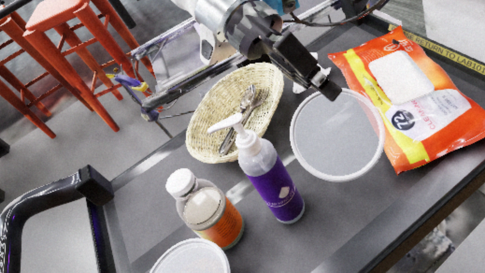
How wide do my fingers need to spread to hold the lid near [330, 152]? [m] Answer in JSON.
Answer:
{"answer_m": 0.118}
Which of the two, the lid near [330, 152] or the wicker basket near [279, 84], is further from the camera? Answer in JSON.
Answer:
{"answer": "wicker basket"}
